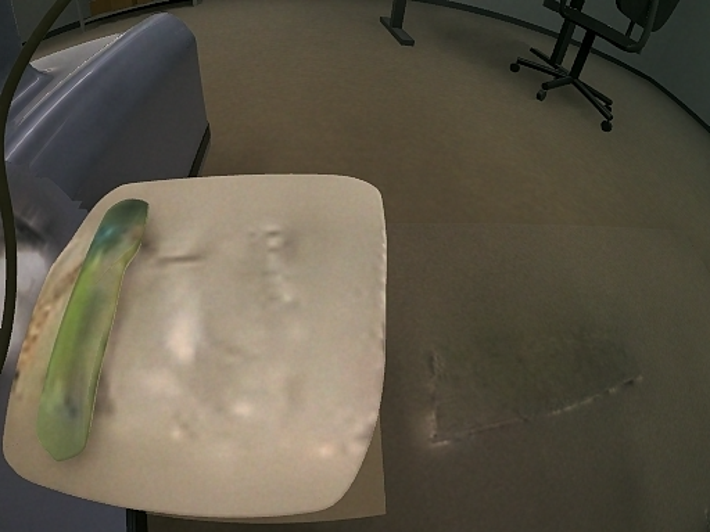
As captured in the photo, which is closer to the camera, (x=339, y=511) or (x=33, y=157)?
(x=33, y=157)

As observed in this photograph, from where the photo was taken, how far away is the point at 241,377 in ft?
0.465

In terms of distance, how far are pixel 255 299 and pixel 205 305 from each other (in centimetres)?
2.6

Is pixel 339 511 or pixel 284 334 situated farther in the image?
pixel 339 511

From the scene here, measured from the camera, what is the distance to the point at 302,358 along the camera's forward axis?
151 millimetres

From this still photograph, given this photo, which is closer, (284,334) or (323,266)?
(284,334)

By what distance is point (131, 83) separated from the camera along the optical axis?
260 millimetres

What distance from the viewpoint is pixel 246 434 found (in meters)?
0.127

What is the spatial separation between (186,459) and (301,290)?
0.099m

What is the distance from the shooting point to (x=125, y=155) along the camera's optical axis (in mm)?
258

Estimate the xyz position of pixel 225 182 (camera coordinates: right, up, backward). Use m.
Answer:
(-0.088, 0.057, -0.217)

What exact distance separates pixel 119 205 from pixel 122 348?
10.2 cm

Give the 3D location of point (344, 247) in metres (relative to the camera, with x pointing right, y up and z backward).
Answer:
(-0.006, 0.011, -0.193)

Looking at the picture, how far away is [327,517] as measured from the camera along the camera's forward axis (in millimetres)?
213

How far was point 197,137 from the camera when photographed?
1.604 feet

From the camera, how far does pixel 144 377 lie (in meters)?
0.134
